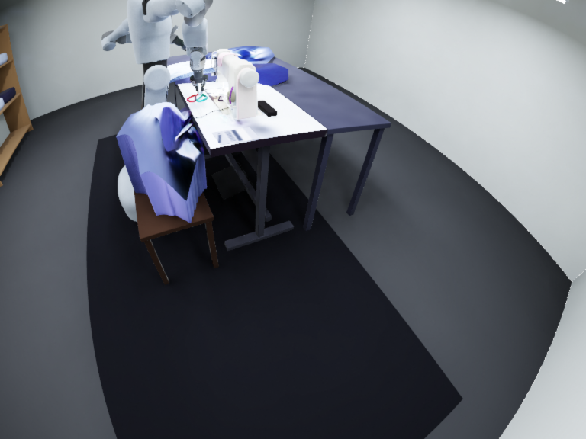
Query: Am I right that the cream sewing machine @ (232,73) is closer to the camera than the spot at pixel (27,228), or not? Return JSON.
Result: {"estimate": true}
Query: What's the as-the-crow-flies distance from the spot at pixel (169,371) to the flat rectangular printed sheet @ (223,139), in meters? Return JSON.
Result: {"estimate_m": 1.06}
Query: What's the camera's distance to the flat rectangular printed sheet @ (223,139), in meters? Return JSON.
Result: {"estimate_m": 1.01}
Query: Next: the stool @ (159,223) or the spot at pixel (276,177), which is closer to the camera? Return JSON.
Result: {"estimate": "stool @ (159,223)"}
